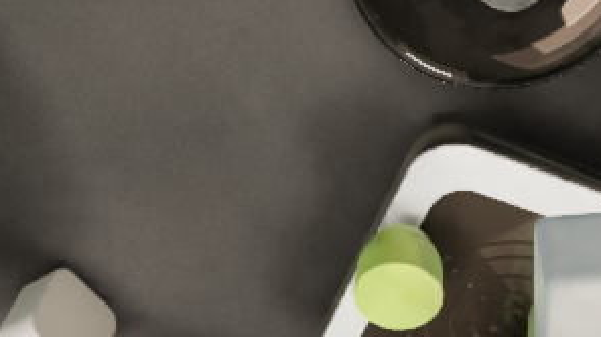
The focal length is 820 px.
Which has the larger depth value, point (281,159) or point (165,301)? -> point (165,301)
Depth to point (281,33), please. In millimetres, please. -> 324
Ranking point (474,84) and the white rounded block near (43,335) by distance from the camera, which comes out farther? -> white rounded block near (43,335)
